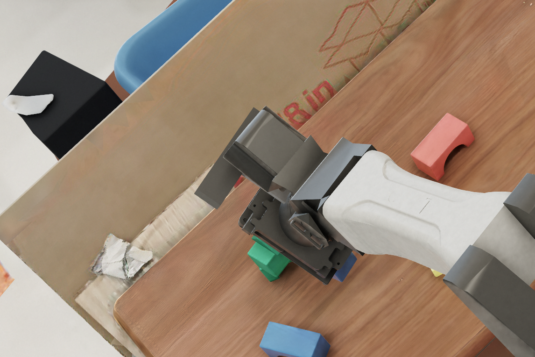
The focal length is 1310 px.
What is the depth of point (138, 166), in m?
1.417
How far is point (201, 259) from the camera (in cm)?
143.4
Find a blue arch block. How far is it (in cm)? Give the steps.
Location: (277, 333)
Edge pixels: (262, 337), (327, 353)
Size in the image = sqrt((327 - 262)**2 + (353 - 337)**2) = 67 px
Actual size ~ 6.6 cm
Depth = focal length * actual size / size in the image = 1310 * 6.6 / 67 = 129.0 cm
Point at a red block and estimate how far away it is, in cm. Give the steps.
Location: (437, 140)
Edge pixels: (421, 170), (464, 122)
Size in the image = sqrt((464 - 421)**2 + (170 - 122)**2) = 64 px
Actual size ~ 6.6 cm
Depth = focal length * actual size / size in the image = 1310 * 6.6 / 64 = 135.1 cm
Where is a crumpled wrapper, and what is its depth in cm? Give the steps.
Location: (122, 266)
Edge pixels: (100, 252), (139, 269)
Size in the image = sqrt((139 - 100)**2 + (269 - 252)**2) = 43 px
Actual size ~ 4.9 cm
Depth = focal length * actual size / size in the image = 1310 * 4.9 / 43 = 149.3 cm
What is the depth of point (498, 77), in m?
1.394
